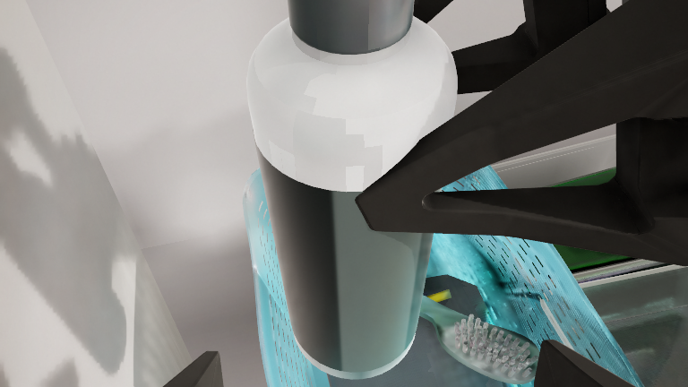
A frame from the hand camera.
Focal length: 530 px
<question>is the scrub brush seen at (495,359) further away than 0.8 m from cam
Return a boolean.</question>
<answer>false</answer>
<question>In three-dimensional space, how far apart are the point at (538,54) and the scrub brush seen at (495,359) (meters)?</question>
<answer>0.258 m</answer>
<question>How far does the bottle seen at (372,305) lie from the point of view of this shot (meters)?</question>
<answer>0.160 m</answer>
